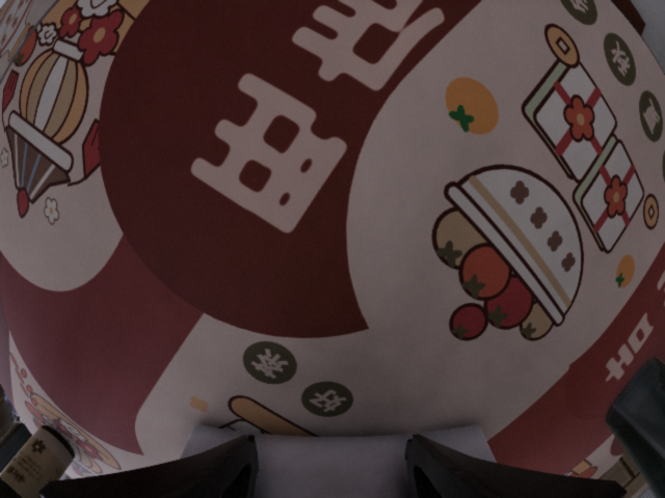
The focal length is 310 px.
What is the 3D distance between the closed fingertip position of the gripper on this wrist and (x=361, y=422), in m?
0.022

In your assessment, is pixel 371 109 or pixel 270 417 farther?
pixel 270 417

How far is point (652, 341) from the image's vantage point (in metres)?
0.109

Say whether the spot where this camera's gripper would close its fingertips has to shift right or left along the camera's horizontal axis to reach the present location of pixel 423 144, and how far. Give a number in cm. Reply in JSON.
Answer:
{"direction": "right", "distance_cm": 2.7}

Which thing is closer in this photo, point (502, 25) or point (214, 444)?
point (502, 25)

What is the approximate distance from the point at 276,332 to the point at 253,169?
0.056m

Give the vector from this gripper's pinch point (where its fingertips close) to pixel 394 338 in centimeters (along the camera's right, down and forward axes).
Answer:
(2.2, -4.4, 0.6)

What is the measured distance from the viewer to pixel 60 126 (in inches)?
3.20

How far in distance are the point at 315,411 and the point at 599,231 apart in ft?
0.459

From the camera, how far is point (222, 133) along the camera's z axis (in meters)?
0.085

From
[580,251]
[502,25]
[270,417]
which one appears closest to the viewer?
[502,25]

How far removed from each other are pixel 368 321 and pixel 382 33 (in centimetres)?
9.4

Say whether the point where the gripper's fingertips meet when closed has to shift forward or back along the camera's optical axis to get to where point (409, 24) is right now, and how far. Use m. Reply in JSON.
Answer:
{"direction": "back", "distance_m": 0.023}

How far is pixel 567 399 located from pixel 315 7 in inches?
8.29

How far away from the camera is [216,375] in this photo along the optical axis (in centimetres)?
11.0

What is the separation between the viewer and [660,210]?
0.087 metres

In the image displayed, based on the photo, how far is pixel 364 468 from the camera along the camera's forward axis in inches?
3.92

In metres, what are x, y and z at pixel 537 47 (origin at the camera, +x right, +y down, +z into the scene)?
(0.072, -0.071, 0.073)

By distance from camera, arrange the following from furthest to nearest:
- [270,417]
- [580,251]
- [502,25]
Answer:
[270,417], [580,251], [502,25]

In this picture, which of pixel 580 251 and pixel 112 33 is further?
pixel 580 251

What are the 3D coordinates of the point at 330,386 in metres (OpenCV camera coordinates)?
(-0.001, 0.053, 0.110)

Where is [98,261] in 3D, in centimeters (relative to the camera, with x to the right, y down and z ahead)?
(-9.4, 0.5, 9.7)

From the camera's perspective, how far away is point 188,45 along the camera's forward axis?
2.99 inches

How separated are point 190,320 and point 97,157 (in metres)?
0.071

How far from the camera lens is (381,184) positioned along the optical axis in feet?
0.291

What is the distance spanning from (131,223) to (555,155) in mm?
153

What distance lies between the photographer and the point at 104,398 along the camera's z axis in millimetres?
120
